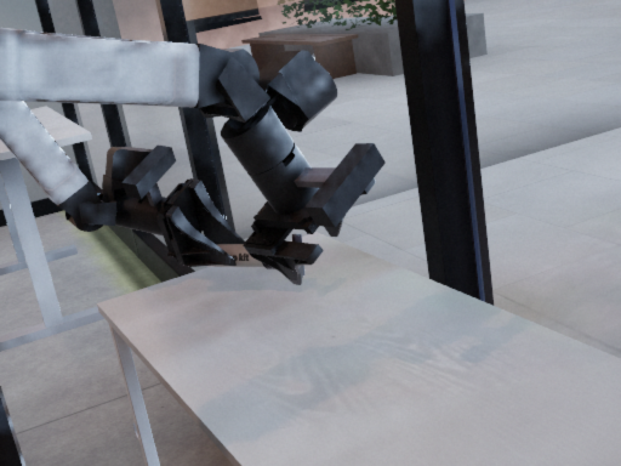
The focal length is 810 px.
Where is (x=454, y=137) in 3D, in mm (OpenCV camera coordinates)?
(217, -144, 1224)

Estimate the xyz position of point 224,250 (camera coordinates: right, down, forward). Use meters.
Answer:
(-0.124, 0.026, 1.178)

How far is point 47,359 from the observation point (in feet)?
9.59

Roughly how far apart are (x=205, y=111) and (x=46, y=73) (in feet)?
0.62

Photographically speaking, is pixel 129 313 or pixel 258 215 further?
pixel 129 313

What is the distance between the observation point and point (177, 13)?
2.35m

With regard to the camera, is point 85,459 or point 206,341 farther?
point 85,459

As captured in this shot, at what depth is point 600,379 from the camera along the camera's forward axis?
0.83 m

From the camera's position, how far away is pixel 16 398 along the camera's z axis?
2.67 meters

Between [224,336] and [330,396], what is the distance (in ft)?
0.78

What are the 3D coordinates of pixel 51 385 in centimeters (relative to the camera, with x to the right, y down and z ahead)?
(-87.0, 51.2, 271.9)

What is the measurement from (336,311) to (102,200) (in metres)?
0.41

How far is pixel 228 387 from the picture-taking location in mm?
939

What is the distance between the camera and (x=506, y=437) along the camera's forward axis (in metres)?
0.76

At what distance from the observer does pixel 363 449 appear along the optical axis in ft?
2.55

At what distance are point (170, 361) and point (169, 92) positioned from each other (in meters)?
0.43

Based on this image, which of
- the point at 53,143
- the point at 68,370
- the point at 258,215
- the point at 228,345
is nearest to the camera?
the point at 258,215

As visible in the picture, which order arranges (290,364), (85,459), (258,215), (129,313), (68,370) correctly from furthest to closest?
(68,370)
(85,459)
(129,313)
(290,364)
(258,215)

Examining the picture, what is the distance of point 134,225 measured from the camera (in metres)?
1.20

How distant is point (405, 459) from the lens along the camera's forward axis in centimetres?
75.1

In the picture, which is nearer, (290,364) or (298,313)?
(290,364)

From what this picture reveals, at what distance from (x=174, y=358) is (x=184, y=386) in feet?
0.28

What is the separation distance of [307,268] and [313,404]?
1.366ft
